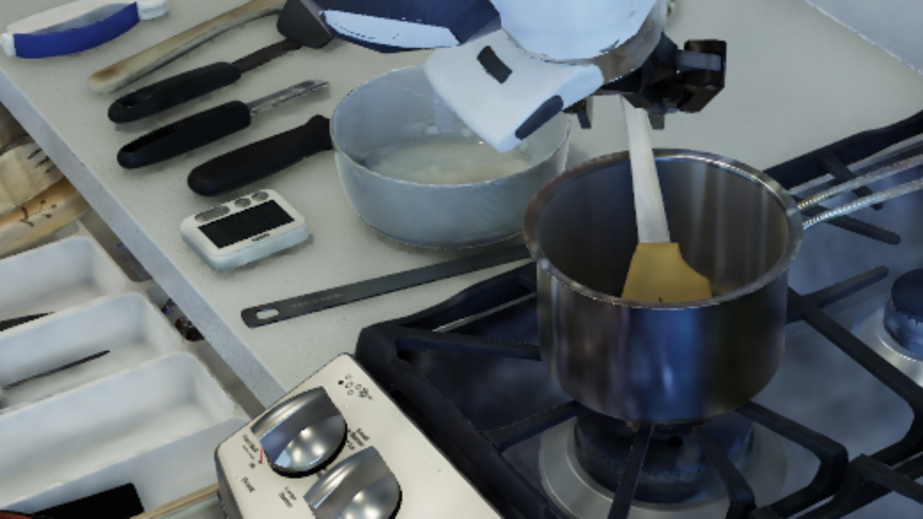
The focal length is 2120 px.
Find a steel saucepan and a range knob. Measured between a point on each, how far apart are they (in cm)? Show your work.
Steel saucepan: pixel (592, 259), depth: about 138.6 cm
Range knob: pixel (289, 431), depth: about 129.3 cm
Offset across the image: about 20.9 cm
Depth offset = 138.6 - 129.3 = 9.3 cm
Straight-line distance = sqrt(offset across the image^2 + depth offset^2) = sqrt(20.9^2 + 9.3^2) = 22.9 cm
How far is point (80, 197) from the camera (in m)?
1.76
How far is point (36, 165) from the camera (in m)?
1.79
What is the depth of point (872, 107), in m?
1.70
